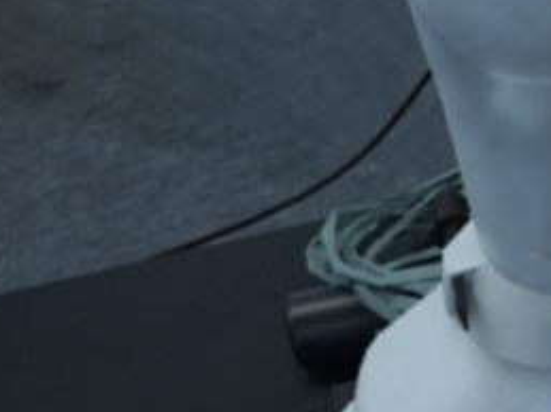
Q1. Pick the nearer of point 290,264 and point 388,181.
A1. point 290,264

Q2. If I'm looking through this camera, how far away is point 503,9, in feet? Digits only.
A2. 3.8

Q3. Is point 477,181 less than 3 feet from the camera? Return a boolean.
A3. false

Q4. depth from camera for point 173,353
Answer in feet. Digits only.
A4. 5.5

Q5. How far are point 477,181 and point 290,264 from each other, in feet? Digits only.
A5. 1.3

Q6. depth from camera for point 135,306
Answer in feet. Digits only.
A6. 5.6

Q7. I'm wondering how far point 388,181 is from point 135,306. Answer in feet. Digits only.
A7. 4.4

